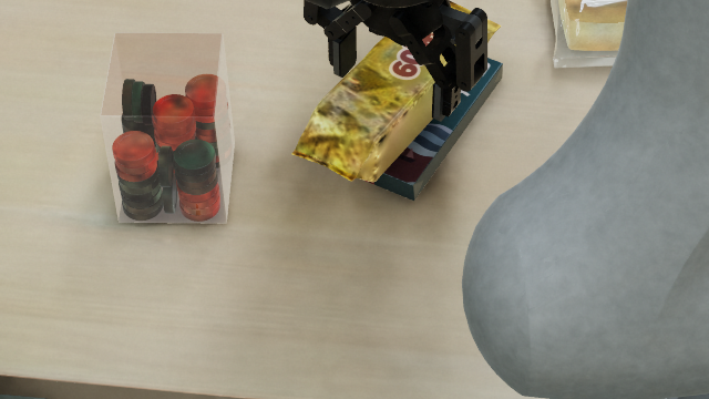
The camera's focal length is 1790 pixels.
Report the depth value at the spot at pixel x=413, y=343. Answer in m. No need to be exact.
1.2

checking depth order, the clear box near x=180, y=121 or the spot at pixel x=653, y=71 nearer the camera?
spot at pixel x=653, y=71

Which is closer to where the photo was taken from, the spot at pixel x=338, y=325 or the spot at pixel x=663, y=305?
spot at pixel x=663, y=305

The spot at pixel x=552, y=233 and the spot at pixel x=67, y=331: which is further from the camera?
spot at pixel x=67, y=331

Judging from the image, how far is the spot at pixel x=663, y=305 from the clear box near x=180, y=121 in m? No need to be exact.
0.5

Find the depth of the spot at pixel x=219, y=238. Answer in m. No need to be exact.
1.3

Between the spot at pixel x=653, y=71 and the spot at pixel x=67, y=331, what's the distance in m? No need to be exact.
0.6

